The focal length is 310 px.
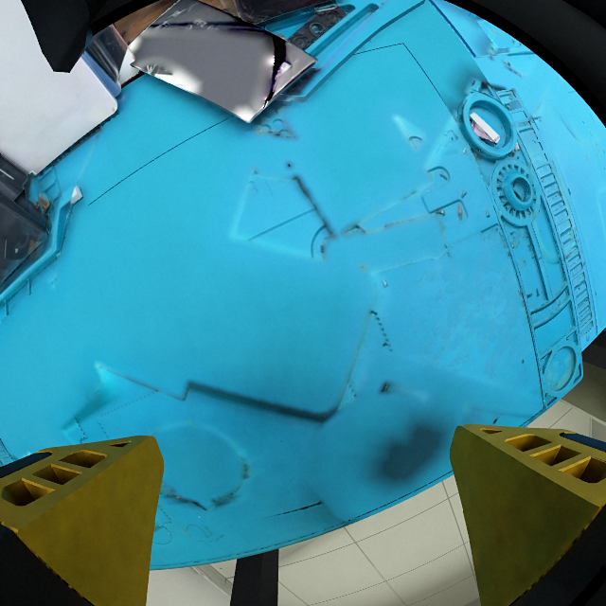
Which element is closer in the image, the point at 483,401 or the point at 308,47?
the point at 308,47

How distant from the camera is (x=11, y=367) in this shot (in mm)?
149

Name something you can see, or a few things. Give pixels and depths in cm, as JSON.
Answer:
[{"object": "reflective screen", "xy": [238, 63], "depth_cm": 12.4}]

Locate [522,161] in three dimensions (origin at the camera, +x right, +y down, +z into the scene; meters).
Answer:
(0.135, -0.087, 0.147)

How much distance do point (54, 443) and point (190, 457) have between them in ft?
0.358

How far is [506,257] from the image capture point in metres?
0.154

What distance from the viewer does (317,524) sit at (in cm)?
16.9

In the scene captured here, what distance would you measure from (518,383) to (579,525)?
0.163 meters

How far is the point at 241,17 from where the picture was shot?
11.5cm

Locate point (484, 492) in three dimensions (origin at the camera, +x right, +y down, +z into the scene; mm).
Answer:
(49, 52, 65)

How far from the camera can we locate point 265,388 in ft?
0.514

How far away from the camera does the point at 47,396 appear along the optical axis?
5.99 inches

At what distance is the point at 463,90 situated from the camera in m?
0.141

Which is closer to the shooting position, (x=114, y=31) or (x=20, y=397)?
(x=114, y=31)

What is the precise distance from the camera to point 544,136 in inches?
5.81

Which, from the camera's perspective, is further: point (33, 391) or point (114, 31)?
point (33, 391)

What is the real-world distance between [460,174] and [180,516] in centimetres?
27.2

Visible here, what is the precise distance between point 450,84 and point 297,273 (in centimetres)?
14.6
